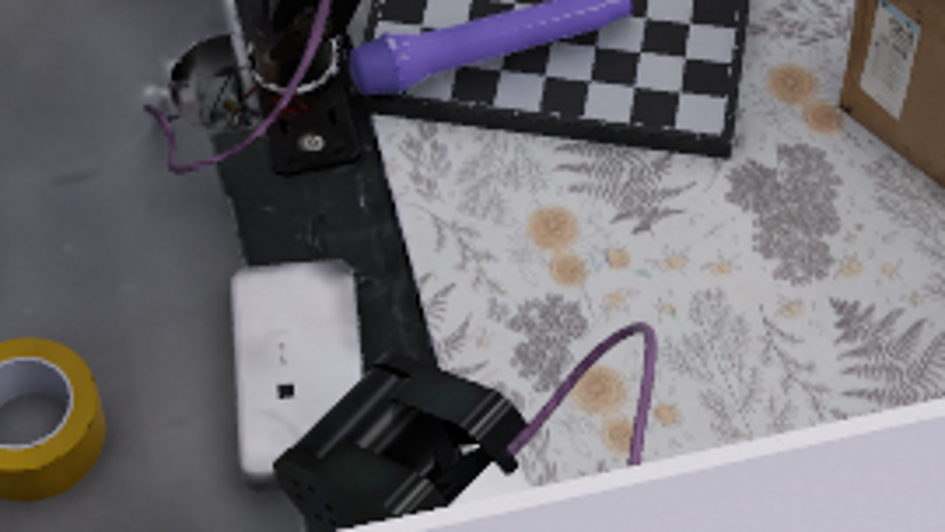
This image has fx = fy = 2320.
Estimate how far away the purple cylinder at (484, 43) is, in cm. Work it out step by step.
Real size ≈ 23.7 cm
Edges: (350, 71), (629, 15)
Size in the image = √((629 - 350)² + (71 - 15)²) = 285 px
Distance = focal length × real size / size in the image = 2320 × 23.7 / 285 = 192.9 cm
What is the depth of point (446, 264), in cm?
179.3
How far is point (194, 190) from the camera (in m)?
1.864
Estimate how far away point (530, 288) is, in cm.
177.3
